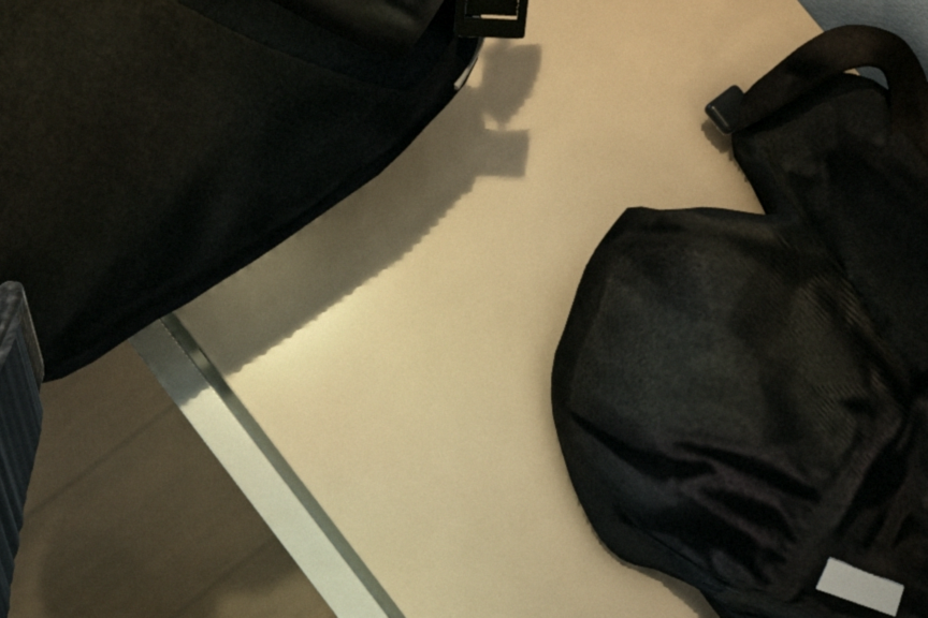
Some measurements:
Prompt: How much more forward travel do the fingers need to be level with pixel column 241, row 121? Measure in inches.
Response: 12.4 in.

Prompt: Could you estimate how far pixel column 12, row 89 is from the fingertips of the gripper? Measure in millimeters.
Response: 354 mm.

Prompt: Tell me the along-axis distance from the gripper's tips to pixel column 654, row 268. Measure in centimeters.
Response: 31.7 cm.

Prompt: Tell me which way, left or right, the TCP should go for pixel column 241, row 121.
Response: Left.

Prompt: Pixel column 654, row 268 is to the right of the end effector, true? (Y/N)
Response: Y.

